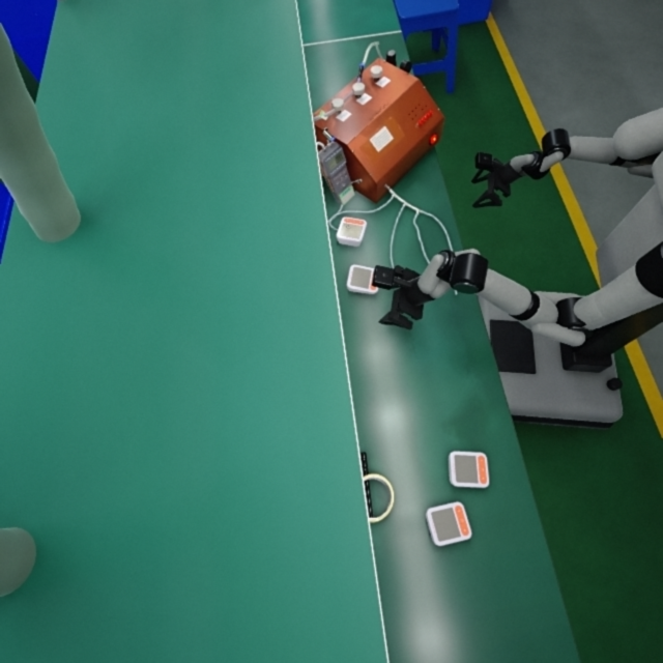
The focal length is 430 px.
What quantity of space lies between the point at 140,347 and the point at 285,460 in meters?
0.196

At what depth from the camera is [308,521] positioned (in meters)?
0.375

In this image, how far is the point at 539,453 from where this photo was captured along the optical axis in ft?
5.245

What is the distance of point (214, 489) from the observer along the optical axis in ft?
1.281

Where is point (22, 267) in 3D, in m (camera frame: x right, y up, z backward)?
(-0.360, 0.074, -0.500)

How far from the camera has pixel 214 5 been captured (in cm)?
67.1

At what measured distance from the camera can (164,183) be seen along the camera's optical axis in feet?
1.758

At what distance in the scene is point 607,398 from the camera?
4.775 feet

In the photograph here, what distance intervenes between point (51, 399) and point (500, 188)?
1.169m

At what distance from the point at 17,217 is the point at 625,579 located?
1899 millimetres

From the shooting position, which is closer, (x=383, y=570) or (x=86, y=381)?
(x=86, y=381)

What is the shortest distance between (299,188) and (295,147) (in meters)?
0.066

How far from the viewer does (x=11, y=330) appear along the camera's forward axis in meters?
0.468

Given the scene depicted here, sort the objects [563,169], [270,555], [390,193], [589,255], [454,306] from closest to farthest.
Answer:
[270,555] → [454,306] → [390,193] → [589,255] → [563,169]

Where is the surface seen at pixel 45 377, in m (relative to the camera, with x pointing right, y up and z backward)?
(-0.296, -0.048, -0.444)

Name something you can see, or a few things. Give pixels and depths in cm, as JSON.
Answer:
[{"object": "grey handheld meter", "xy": [334, 155], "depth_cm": 110.2}, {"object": "white digital monitor", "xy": [345, 234], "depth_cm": 113.8}, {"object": "orange test machine", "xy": [391, 104], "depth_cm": 113.7}]

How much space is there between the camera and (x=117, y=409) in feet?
1.397
